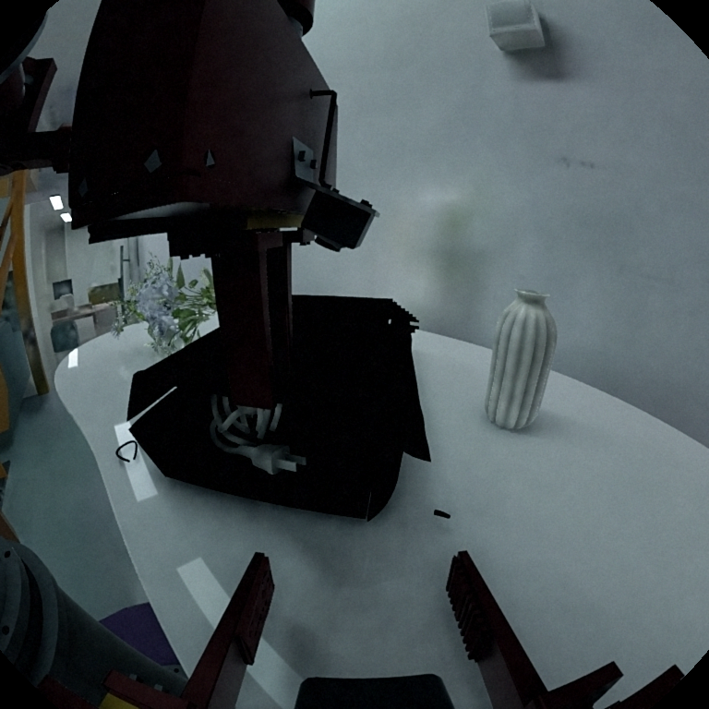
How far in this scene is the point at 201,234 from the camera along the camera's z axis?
95mm

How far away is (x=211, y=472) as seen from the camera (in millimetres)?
205

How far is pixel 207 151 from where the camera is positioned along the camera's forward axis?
0.182 feet

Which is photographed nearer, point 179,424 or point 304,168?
point 304,168

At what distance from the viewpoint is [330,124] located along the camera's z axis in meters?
0.12

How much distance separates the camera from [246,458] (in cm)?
22.5

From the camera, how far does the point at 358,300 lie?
0.41 meters

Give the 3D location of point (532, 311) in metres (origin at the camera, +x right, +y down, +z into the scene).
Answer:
(0.150, -0.036, 0.238)

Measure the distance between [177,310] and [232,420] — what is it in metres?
0.34

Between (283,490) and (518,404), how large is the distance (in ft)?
0.68

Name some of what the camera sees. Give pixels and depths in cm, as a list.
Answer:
- white ribbed vase (521, 357): 24.6 cm

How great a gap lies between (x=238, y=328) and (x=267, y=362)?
0.02 metres

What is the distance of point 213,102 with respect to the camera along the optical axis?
0.168ft

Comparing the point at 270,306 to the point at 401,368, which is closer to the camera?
the point at 270,306

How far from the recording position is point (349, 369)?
0.19 m

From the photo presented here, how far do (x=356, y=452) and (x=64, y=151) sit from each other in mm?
498

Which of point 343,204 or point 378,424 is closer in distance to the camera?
point 343,204

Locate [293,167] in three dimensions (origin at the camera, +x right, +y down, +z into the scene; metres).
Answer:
(-0.024, -0.072, 0.106)
